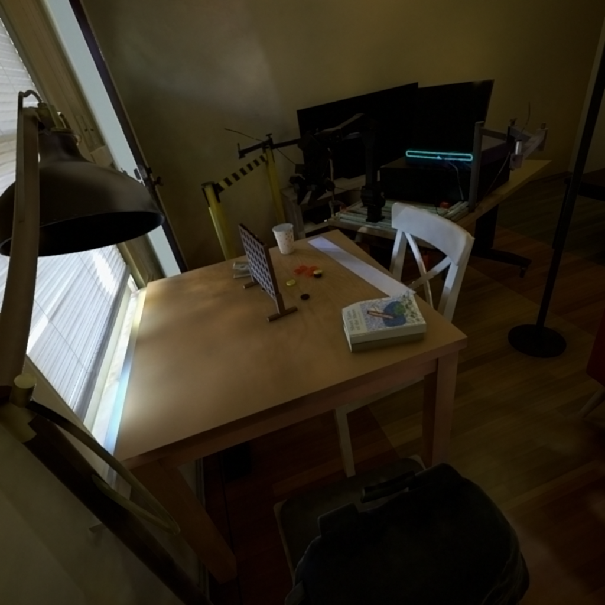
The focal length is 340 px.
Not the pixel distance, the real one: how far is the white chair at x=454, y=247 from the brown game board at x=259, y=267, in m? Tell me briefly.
Straight-line distance, the white chair at x=454, y=247 to the brown game board at x=259, y=267: 0.61 m.

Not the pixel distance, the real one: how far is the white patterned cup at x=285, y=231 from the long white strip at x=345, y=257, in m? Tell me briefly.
Straight-line distance, the white patterned cup at x=285, y=231 to the long white strip at x=345, y=257: 0.28 m.

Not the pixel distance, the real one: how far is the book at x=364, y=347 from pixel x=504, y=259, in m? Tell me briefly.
Straight-line distance, the book at x=364, y=347 to pixel x=504, y=259: 1.90 m.

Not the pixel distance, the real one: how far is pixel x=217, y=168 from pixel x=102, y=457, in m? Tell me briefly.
Straight-line distance, pixel x=217, y=168 to pixel x=102, y=457: 2.84 m.

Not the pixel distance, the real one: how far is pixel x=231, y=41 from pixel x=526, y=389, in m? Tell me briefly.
Straight-line distance, pixel x=231, y=41 to pixel x=526, y=389: 2.85 m.

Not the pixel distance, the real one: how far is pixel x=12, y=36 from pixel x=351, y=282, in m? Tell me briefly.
Straight-line distance, pixel x=12, y=36 to pixel x=351, y=282: 1.31 m.

